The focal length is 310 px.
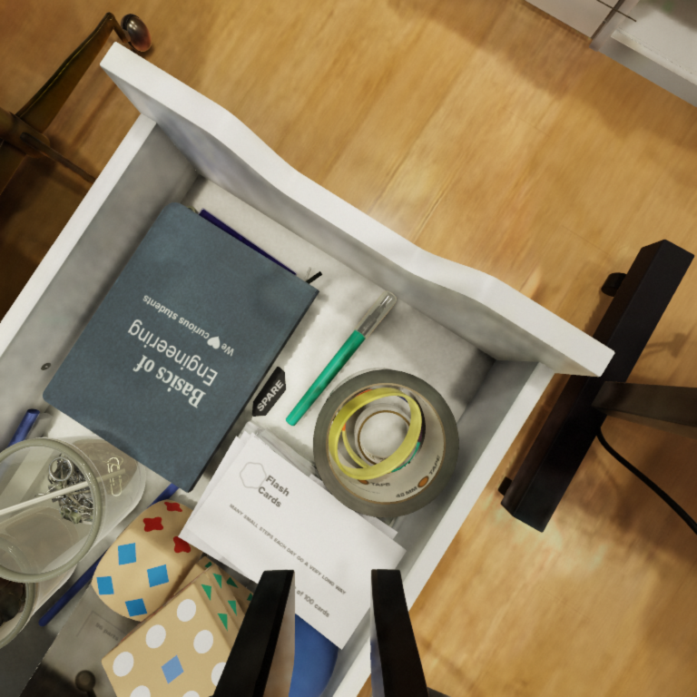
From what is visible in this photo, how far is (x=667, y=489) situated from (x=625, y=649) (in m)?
0.39

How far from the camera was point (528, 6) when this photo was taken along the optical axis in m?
0.77

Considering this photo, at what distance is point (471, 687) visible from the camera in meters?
0.74

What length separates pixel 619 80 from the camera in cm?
76.3

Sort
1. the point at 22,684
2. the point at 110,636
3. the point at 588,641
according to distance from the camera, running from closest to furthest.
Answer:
1. the point at 110,636
2. the point at 22,684
3. the point at 588,641

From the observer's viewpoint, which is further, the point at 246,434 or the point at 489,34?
the point at 489,34

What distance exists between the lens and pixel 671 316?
752mm

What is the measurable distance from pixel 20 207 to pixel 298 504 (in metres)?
1.06

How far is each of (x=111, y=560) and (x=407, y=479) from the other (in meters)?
0.20

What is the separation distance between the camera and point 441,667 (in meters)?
0.74

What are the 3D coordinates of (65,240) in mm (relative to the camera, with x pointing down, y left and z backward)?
(-70, 183, -201)

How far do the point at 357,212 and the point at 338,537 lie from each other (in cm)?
21.2

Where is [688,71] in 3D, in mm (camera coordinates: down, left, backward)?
(-646, -792, -725)

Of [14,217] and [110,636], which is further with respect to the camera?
[14,217]

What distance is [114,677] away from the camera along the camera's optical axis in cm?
16.5

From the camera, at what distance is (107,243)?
8.72 inches

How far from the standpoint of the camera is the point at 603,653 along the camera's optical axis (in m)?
0.74

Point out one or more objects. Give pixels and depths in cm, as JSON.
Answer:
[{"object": "green craft knife", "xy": [344, 354], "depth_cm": 24.6}, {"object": "dark blue book", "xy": [220, 303], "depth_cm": 23.2}, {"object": "brown chair", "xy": [14, 133], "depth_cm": 62.8}, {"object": "yellow wristband", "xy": [349, 408], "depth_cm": 20.3}]
